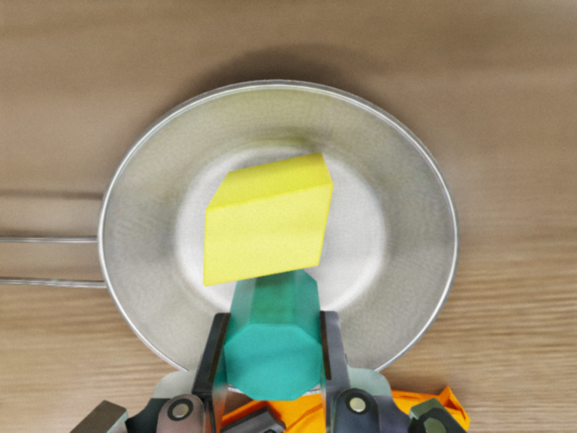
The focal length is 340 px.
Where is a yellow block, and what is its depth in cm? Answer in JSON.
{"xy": [293, 218], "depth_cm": 10.2}
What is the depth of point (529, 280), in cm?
16.0
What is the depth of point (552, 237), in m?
0.15
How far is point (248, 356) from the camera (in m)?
0.12
